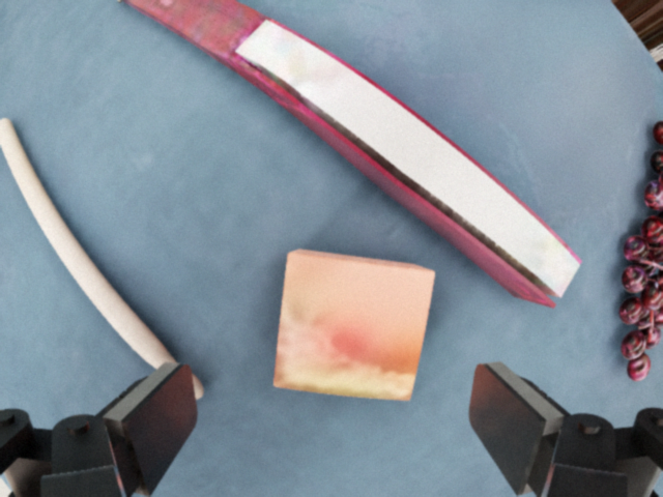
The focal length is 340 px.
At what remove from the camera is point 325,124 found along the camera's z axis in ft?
0.462

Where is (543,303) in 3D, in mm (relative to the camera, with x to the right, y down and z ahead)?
(97, 25, 135)

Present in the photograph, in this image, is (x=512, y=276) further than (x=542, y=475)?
Yes

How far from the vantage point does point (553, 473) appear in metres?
0.034

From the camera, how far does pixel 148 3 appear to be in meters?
0.151

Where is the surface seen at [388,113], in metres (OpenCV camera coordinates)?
(0.025, -0.058, 0.138)

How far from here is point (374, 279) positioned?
130 mm

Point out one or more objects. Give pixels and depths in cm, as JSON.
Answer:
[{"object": "dark red folded fan", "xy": [378, 130], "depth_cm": 13.8}, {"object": "orange block", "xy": [373, 302], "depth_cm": 13.0}]

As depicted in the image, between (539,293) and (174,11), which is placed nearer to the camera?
(539,293)

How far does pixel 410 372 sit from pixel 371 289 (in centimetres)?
3.9

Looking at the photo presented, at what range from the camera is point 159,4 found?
0.151 metres

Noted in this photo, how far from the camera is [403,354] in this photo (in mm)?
131

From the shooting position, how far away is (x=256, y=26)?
0.147 meters

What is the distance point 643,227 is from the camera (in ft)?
0.497

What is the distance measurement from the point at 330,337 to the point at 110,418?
88 mm

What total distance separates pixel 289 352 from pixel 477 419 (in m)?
0.075

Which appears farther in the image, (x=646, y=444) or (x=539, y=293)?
(x=539, y=293)

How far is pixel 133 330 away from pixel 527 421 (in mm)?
175
